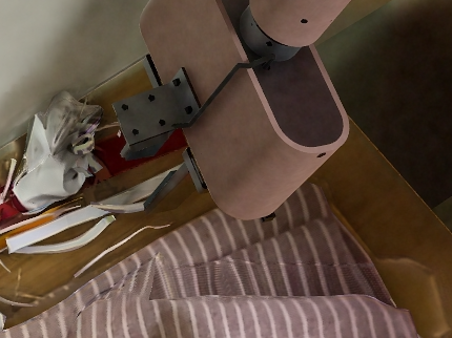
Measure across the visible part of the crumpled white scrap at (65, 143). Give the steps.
Physical span ~ 6.9 cm
Opposite edges: (49, 205), (77, 101)
Apparent span = sqrt((77 - 49)**2 + (205 - 101)**2) = 108 px
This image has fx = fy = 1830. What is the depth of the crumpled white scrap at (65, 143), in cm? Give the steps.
Distance from the camera = focal length * physical span / apparent span = 1830 * 6.9 / 108 = 116.9 cm
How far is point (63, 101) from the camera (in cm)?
114.9
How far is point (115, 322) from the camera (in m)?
1.060
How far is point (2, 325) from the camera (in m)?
1.077
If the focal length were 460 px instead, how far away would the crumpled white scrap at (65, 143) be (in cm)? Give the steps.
Distance from the camera = focal length * physical span / apparent span = 460 * 6.9 / 108 = 29.4 cm
